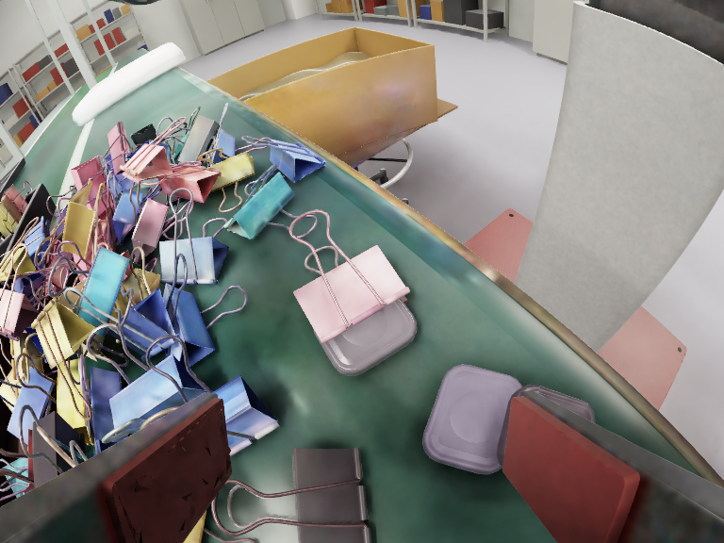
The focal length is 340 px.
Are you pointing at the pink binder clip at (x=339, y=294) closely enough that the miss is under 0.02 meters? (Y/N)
N.
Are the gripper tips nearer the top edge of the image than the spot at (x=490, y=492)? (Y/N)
Y.
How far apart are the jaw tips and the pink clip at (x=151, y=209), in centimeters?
27.8 centimeters.
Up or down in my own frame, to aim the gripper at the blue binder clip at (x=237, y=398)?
Down.
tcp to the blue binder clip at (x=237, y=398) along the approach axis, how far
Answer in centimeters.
6.5 centimeters.
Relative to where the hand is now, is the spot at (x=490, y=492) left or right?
Right.
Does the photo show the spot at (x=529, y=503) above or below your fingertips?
Below.
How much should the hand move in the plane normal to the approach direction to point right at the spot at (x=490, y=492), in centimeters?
5.5 centimeters to the right / 5.5 centimeters down.
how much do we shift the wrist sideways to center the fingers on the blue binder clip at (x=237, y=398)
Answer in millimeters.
58 millimeters to the left.
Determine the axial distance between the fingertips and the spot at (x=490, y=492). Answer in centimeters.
5.0 centimeters.
